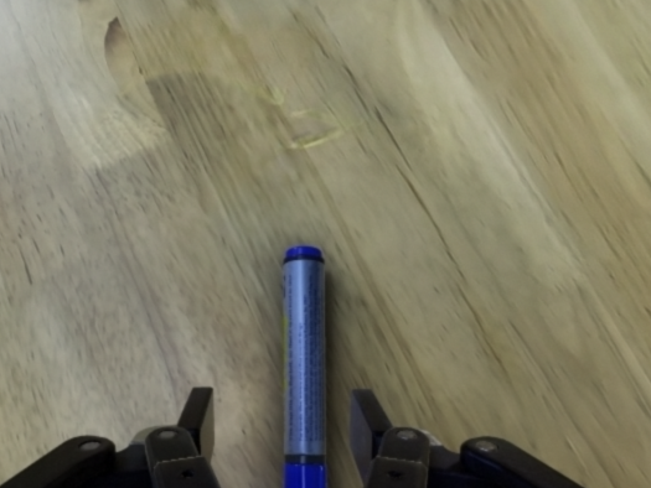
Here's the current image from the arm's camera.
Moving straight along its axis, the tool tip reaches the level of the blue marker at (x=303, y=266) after 5.4 centimetres.
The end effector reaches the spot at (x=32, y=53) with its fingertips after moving 13.2 centimetres left, 15.2 centimetres up and 12.9 centimetres forward.
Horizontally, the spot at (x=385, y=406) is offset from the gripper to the right.
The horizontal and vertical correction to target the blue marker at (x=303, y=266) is 1.0 centimetres right and 4.5 centimetres up.
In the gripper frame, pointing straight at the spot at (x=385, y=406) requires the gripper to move down.
